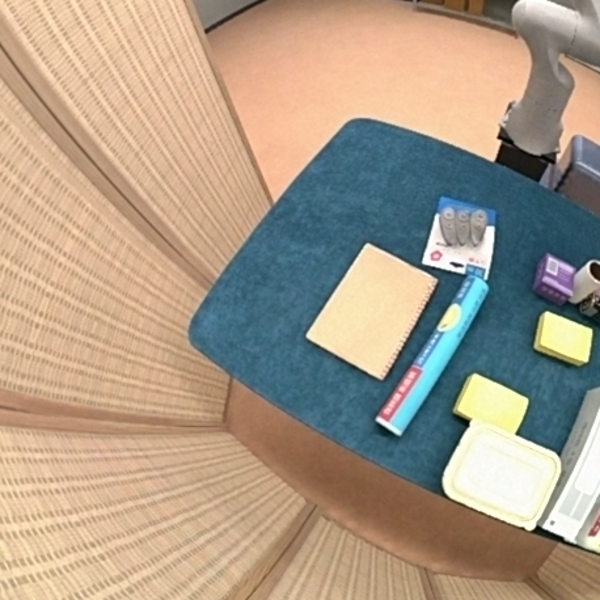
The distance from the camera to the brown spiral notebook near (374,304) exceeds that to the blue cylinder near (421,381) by 4 inches.
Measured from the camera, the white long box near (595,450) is 13 inches away.
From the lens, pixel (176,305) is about 36 inches away.
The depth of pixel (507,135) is 25 inches.
